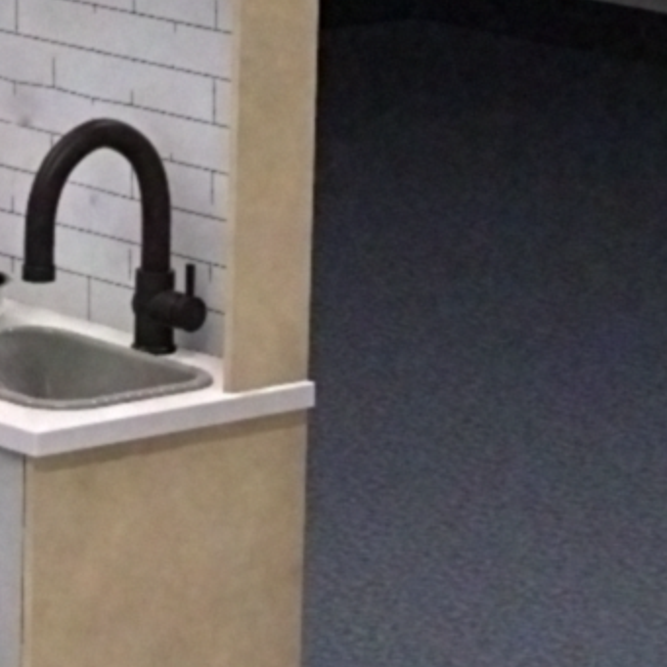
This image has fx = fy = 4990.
Input: I need the actual distance from the tap spout near [149, 171] to the sink basin near [40, 362], not the on-screen one. Use cm. Roughly is fine. Say it as you would aloud.
Output: Twenty centimetres.
Input: i need the depth for point [169, 220]
Use cm. Roughly is fine. Say it as you would aloud.
Output: Three hundred ninety-three centimetres.
Input: What is the depth value of point [61, 337]? Use cm. Roughly is fine. Say it as you would aloud.
Output: Three hundred ninety-nine centimetres.
